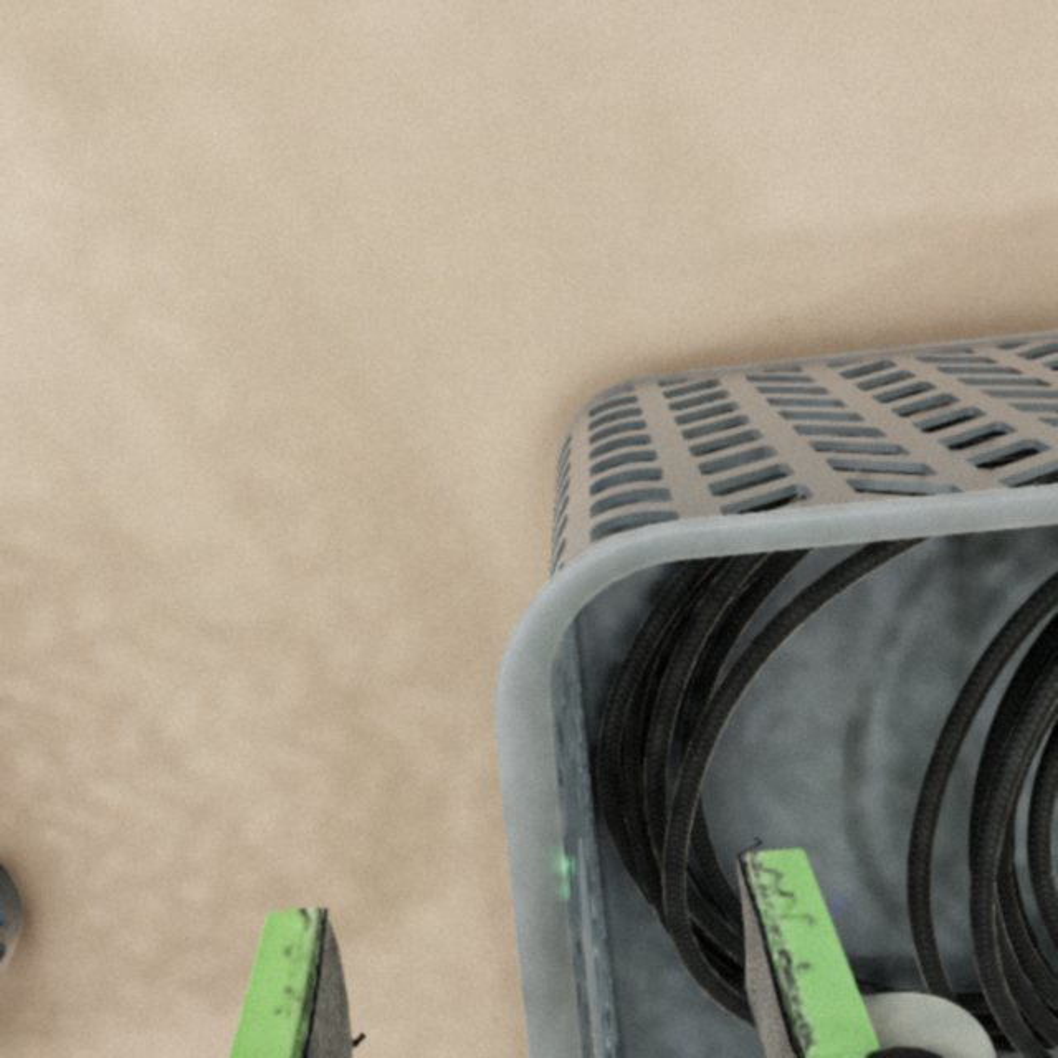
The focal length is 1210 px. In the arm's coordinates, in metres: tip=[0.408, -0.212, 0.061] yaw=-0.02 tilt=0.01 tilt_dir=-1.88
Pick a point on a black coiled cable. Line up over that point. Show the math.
Black coiled cable: at (629, 703)
Going straight down, the gripper lands at: (522, 587)
Gap right in the image: about 0.022 m
Gap up in the image: about -0.026 m
Image right, in the arm's axes = (cos(yaw), sin(yaw)) = (cos(-0.02), sin(-0.02)) = (1.000, -0.020)
Image up, in the arm's axes = (-sin(yaw), cos(yaw)) = (0.020, 1.000)
Move = gap right * image right + gap up * image up = 0.022 * (1.000, -0.020) + (-0.026) * (0.020, 1.000) = (0.021, -0.026) m
New position = tip + move = (0.408, -0.212) + (0.021, -0.026) = (0.429, -0.238) m
Distance to move = sqrt(0.021^2 + (-0.026)^2) = 0.033 m
Lined up before the move (within 0.02 m)? 0.033 >= 0.02, so no
